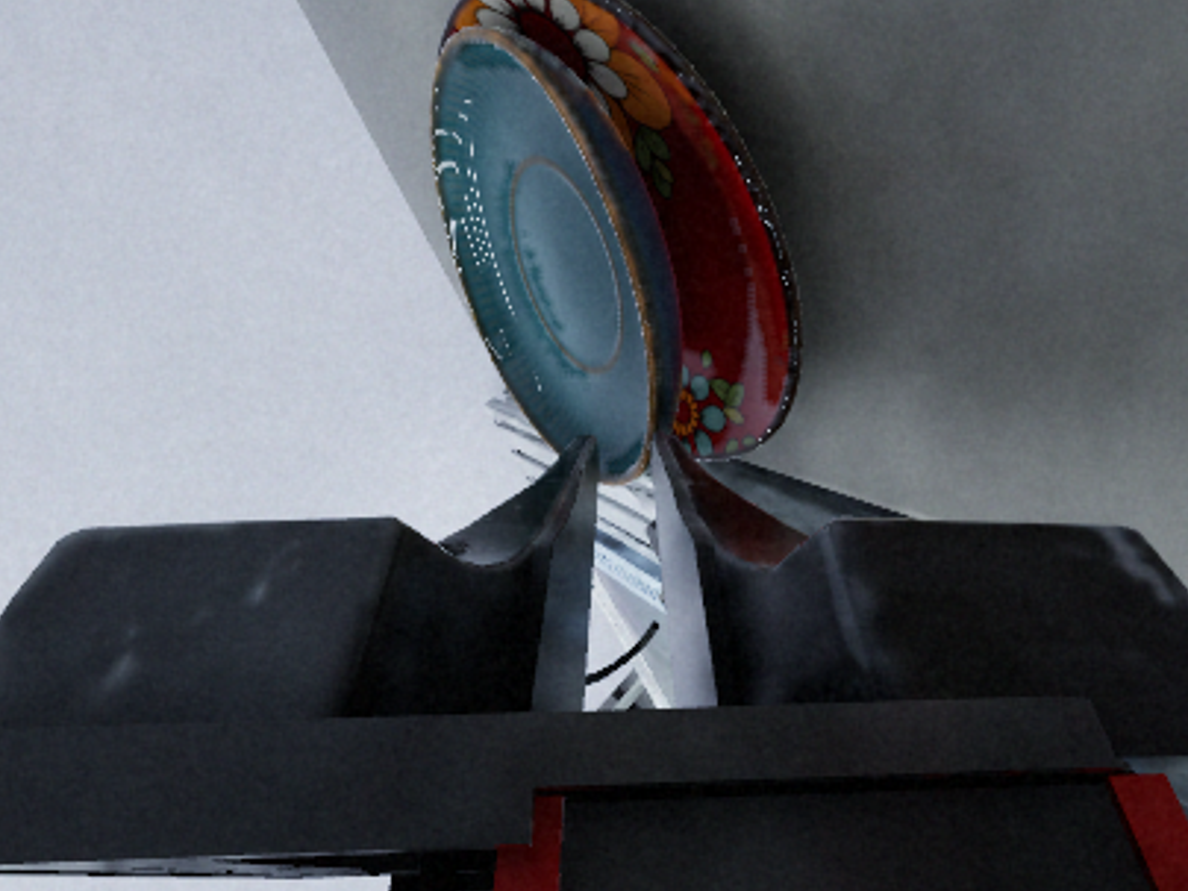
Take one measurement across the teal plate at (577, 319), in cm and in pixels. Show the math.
True size ≈ 12.5 cm
Edges: (484, 27), (635, 479)
Size in the image = sqrt((635 - 484)^2 + (479 - 27)^2) = 477 px
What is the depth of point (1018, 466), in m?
0.138
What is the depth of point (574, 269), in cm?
18.0
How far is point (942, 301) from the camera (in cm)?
12.9
